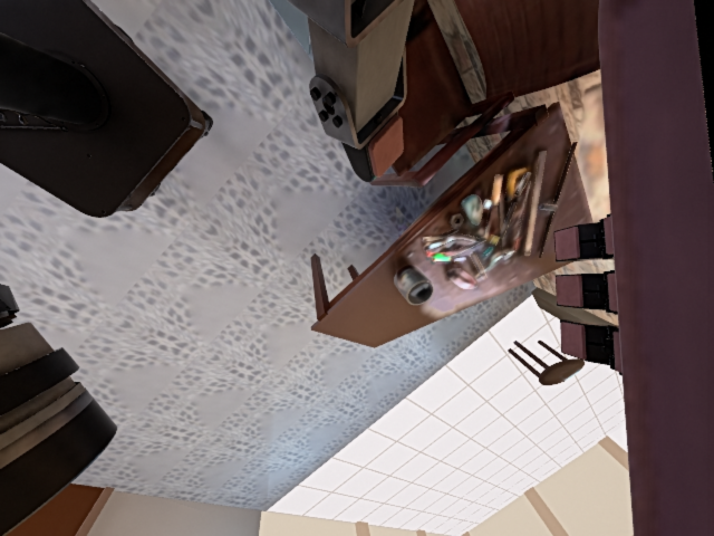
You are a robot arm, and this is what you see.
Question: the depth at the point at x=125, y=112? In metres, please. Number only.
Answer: 0.749

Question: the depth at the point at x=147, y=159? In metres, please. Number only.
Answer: 0.813

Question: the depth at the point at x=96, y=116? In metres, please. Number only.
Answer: 0.723

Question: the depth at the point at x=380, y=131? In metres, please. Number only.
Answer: 0.097

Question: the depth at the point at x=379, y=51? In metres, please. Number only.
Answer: 0.068

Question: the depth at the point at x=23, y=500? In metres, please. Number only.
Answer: 0.137

